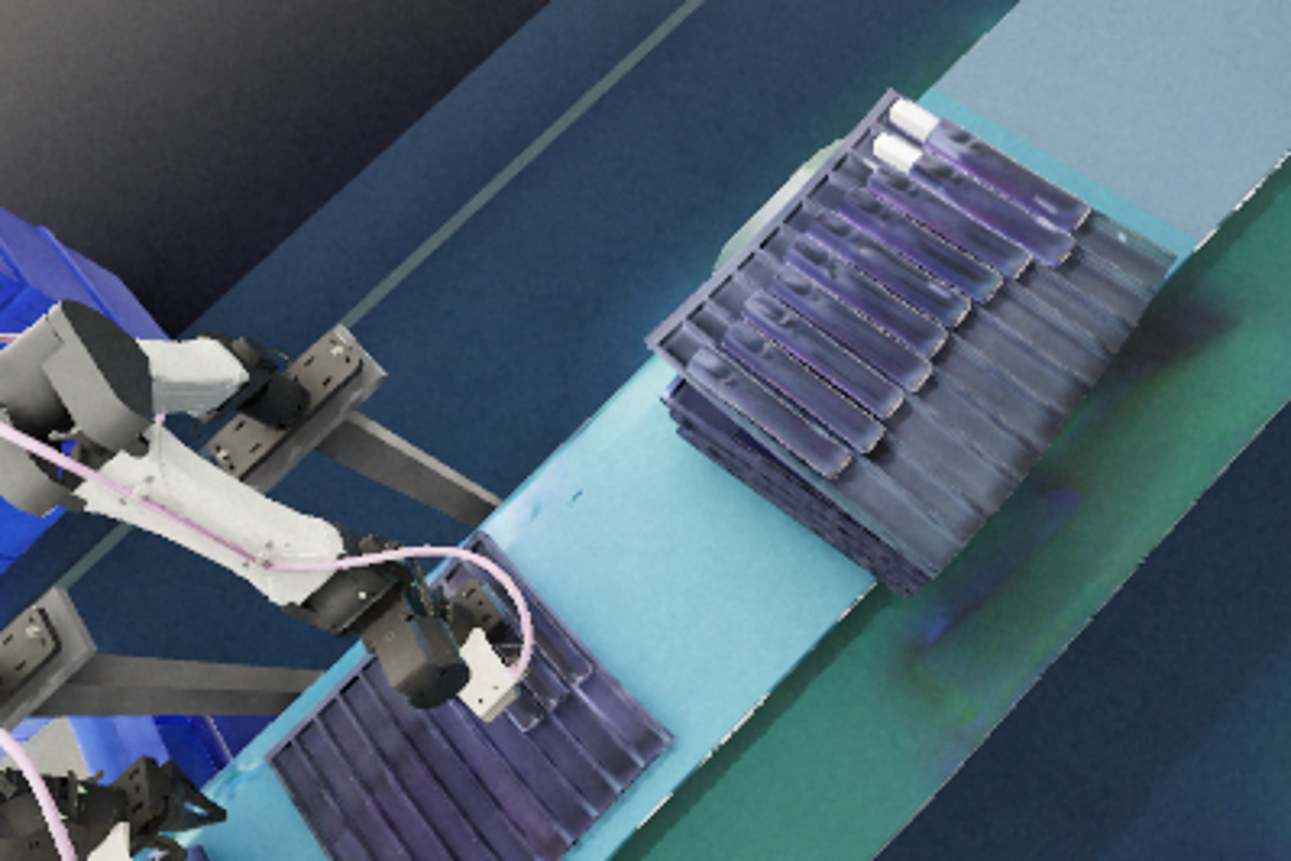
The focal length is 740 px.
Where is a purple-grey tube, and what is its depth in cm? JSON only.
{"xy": [839, 409], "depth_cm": 69.8}
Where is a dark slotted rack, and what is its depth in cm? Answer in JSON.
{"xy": [962, 448], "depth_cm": 70.4}
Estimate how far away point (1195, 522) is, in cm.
156.4
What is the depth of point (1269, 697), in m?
1.441
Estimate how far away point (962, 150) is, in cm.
76.8
